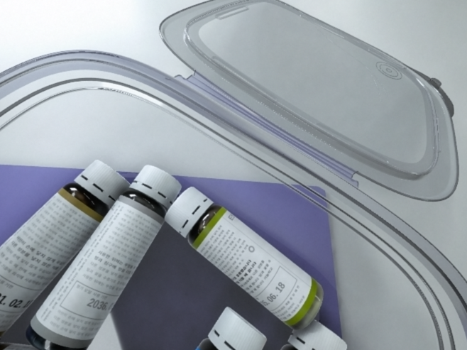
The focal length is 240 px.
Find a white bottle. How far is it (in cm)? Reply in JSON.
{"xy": [46, 249], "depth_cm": 9.6}
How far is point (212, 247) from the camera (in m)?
0.106
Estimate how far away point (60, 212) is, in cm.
10.0
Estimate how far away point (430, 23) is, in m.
0.232
